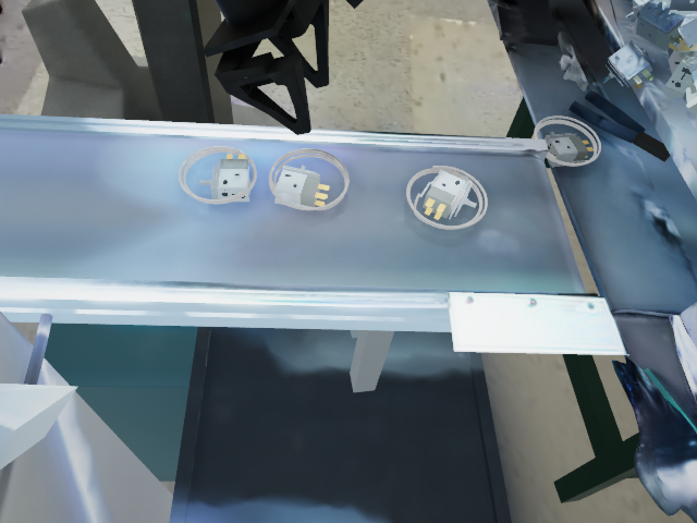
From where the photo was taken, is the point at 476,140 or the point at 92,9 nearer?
the point at 476,140

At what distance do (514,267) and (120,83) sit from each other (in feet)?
3.10

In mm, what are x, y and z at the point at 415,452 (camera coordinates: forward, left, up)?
(684, -85, -244)

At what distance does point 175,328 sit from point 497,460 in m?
0.47

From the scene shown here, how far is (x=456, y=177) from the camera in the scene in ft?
1.89

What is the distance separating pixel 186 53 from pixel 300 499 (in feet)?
2.63

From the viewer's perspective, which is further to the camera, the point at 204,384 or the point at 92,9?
the point at 92,9

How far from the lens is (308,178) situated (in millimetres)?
557

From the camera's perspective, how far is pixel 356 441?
0.68 m

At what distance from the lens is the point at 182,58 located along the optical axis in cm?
100.5

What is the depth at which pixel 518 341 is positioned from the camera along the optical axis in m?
0.49

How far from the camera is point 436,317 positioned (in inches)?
20.24

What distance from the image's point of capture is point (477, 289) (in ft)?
1.72

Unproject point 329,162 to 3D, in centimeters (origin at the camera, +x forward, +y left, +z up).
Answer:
(60.5, 2.2, 11.2)

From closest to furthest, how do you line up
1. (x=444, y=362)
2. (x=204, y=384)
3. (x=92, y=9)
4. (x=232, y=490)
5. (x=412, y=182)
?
(x=412, y=182) < (x=232, y=490) < (x=204, y=384) < (x=444, y=362) < (x=92, y=9)

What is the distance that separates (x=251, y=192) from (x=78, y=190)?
177 mm

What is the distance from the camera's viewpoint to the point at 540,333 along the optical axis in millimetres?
494
